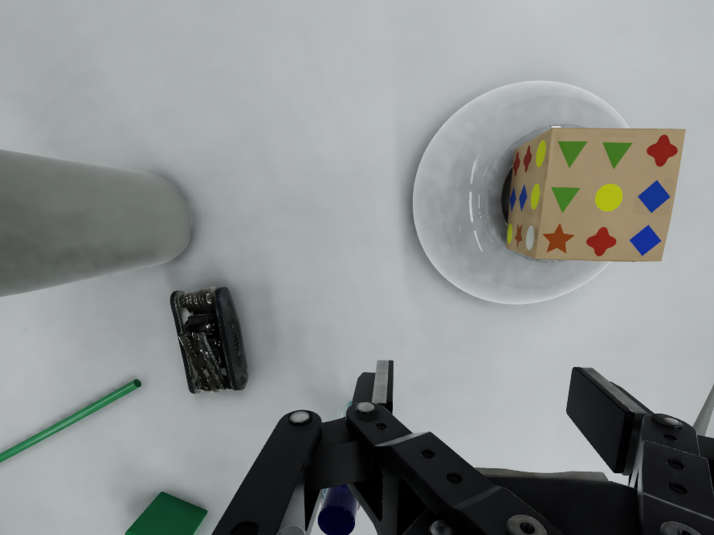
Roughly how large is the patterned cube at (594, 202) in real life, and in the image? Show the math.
Real size: about 5.4 cm
Opposite edges: (593, 260), (597, 127)
Size in pixels = sqrt((597 - 593)^2 + (260 - 127)^2) = 133 px
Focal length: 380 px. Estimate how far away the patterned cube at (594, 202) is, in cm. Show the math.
Depth = focal length * real size / size in pixels = 380 * 5.4 / 133 = 15.4 cm
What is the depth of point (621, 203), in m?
0.160
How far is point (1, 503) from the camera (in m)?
0.383
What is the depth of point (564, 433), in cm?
33.4
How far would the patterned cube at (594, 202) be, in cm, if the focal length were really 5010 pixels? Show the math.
Depth = focal length * real size / size in pixels = 5010 * 5.4 / 133 = 203.4 cm
